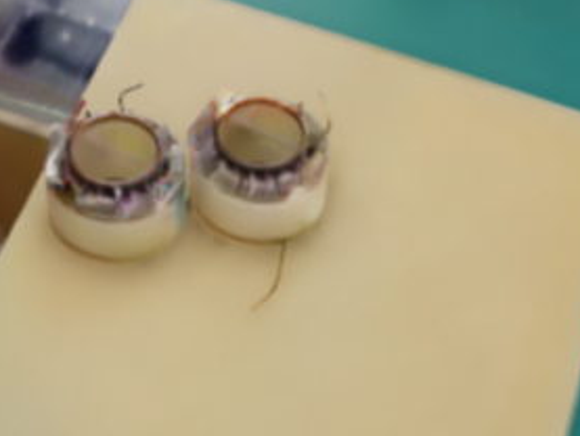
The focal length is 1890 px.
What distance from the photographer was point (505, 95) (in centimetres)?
81.6

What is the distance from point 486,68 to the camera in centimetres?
83.0

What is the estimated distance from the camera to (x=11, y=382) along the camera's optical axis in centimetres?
71.3

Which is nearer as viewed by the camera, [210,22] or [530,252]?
[530,252]

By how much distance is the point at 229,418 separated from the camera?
0.708 m

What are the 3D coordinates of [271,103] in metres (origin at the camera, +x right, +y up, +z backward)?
(-0.008, 0.046, -0.757)

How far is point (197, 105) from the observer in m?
0.804

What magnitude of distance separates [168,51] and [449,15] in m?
0.128

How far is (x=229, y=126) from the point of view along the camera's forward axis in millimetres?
760

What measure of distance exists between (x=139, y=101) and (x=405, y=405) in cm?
18.4

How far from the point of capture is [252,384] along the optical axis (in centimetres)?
71.8

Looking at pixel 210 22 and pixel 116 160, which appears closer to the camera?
pixel 116 160

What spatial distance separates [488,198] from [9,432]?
221 millimetres

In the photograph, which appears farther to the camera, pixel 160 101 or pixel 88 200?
pixel 160 101

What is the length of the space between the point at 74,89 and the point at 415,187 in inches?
13.06

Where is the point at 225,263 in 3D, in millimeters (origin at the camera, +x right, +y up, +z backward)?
(-26, -18, -753)

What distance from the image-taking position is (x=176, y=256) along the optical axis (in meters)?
0.754

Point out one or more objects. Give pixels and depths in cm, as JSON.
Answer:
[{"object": "white hollow cylinder", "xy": [277, 128], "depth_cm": 76.7}]
